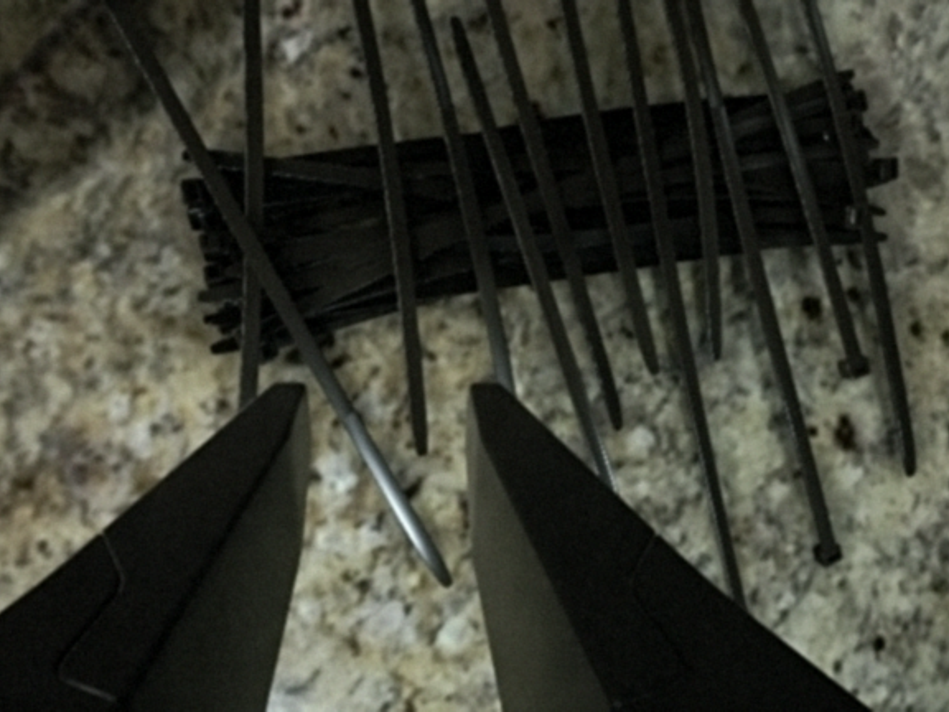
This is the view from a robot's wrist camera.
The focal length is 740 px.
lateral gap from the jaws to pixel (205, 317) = left 5 cm
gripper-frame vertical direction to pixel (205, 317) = down
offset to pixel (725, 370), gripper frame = right 10 cm, down 7 cm and forward 12 cm
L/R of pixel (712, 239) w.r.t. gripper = right
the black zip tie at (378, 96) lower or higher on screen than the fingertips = higher
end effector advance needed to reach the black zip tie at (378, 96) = 13 cm
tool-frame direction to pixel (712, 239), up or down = down
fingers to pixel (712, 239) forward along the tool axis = 12 cm
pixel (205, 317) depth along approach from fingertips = 9 cm
